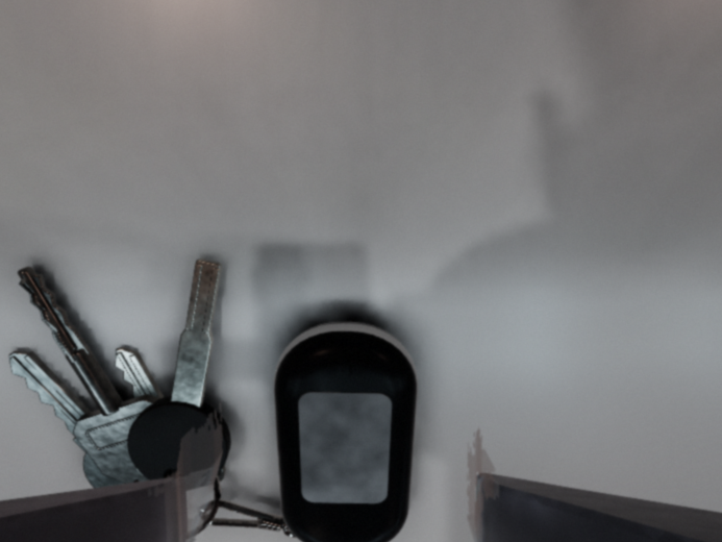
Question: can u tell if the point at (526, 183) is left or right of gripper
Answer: right

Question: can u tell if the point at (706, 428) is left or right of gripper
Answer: right

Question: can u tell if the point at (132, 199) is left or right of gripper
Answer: left

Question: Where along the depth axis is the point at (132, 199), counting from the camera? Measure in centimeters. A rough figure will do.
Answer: 12 centimetres

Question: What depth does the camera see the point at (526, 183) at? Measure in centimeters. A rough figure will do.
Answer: 12 centimetres

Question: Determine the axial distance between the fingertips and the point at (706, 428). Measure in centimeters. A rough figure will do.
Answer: 6 centimetres

